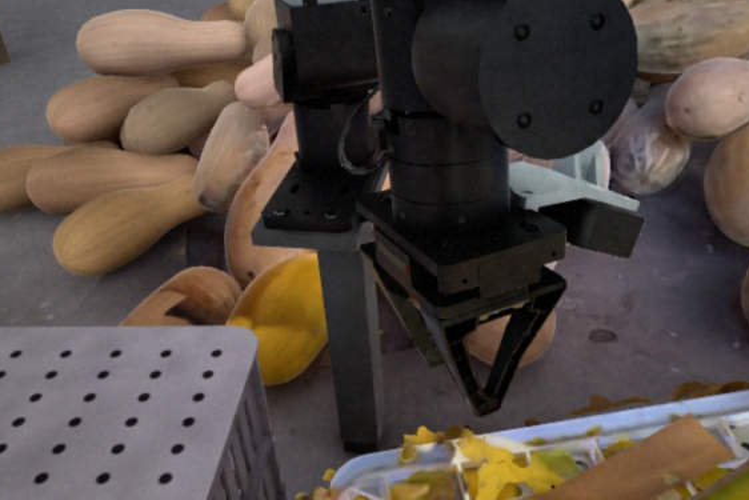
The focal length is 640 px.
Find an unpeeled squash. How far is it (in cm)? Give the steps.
Location: (693, 110)
Edge pixels: (701, 61), (744, 122)
Size in pixels = √((744 − 701)² + (122 − 61)²) = 75 px
Actual size ≈ 12.5 cm
Distance = focal length × actual size / size in pixels = 640 × 12.5 / 75 = 106.7 cm
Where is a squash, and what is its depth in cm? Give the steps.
Location: (143, 34)
Edge pixels: (76, 43), (246, 43)
Size in pixels = 246 − 76 = 170 px
Actual size ≈ 30.3 cm
Distance = focal length × actual size / size in pixels = 640 × 30.3 / 170 = 114.1 cm
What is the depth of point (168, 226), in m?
1.045
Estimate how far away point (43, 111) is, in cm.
156.2
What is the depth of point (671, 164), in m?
1.069
